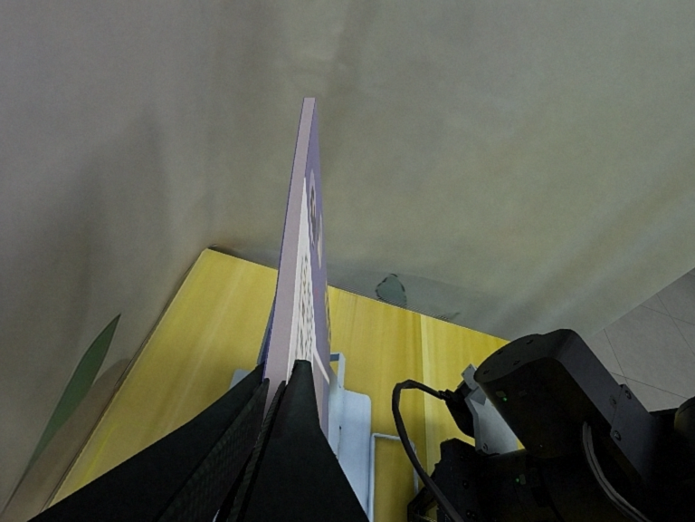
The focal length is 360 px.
<question>please estimate depth for the picture book at [299, 266]
Measure in inches. A rough figure will do. Number only.</question>
<answer>4</answer>
<question>please estimate depth for pixel [447, 145]
Measure in inches. A rough figure will do. Number only.</question>
<answer>17</answer>
<question>please estimate depth for pixel [204, 72]
Measure in inches. A rough figure will do. Number only.</question>
<answer>12</answer>
